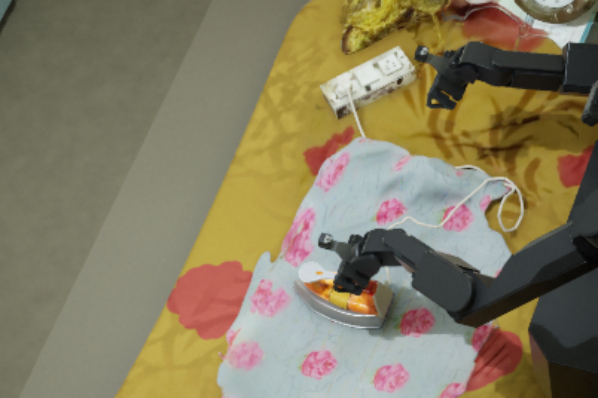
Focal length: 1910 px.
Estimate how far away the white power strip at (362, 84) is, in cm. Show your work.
True span ≈ 22.3 cm
Edge pixels: (327, 103), (410, 61)
Apparent span = √((410 - 327)² + (103 - 61)²) = 93 px
Distance from the camera = focal length · true span / apparent span = 1910 · 22.3 / 93 = 458.0 cm
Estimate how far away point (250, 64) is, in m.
4.718
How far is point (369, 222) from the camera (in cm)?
438.4
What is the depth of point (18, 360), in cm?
439.8
